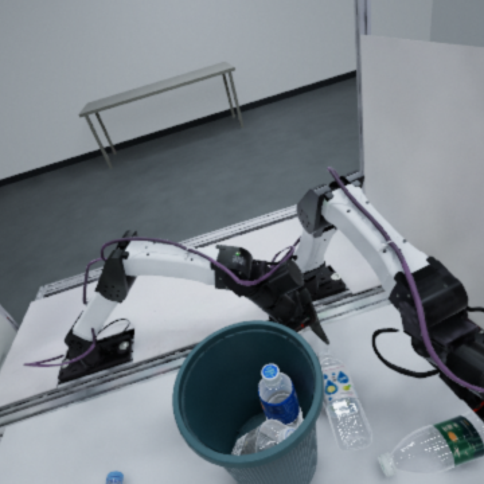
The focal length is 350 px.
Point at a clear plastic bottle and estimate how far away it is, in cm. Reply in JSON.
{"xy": [338, 397], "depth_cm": 65.5}
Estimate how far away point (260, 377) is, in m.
0.676
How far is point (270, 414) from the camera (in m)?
0.591
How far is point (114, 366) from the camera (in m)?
0.936
